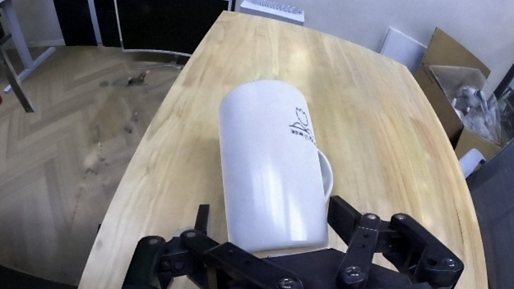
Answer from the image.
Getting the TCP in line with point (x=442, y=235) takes 24.4cm right and 6.4cm down.
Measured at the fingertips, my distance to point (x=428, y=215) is 23.1cm.
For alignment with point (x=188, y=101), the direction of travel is left.
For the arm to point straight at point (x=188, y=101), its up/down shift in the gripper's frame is 7.9cm up.
